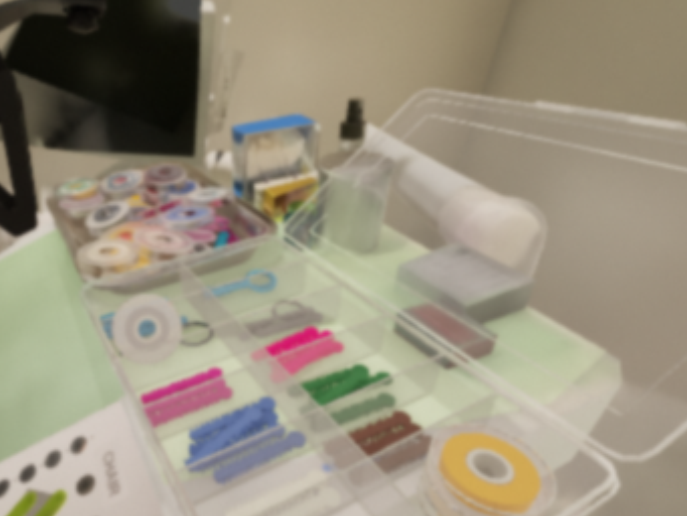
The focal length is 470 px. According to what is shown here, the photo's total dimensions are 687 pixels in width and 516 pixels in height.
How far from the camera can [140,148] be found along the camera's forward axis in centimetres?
86.4

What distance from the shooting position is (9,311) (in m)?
0.37

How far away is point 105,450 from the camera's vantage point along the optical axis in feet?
0.82

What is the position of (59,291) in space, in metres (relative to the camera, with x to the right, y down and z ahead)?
(-0.266, 0.030, 0.382)

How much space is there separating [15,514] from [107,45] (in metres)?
0.73

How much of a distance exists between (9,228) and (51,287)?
213 millimetres

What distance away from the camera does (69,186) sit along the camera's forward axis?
503mm

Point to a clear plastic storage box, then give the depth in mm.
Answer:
(599, 287), 322 mm

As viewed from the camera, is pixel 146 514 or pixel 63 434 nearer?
pixel 146 514

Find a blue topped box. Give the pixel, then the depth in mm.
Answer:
[279,150], 549 mm

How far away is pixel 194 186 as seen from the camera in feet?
1.74

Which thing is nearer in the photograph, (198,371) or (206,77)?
(198,371)

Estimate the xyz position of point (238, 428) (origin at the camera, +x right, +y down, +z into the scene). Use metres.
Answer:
(-0.063, 0.100, 0.265)

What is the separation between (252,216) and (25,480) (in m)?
0.32

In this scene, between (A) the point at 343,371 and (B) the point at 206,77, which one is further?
(B) the point at 206,77

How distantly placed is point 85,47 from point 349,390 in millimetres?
731

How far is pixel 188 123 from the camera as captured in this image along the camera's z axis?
0.85 metres

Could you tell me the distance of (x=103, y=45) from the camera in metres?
0.71

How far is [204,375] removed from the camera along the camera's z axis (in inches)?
11.91
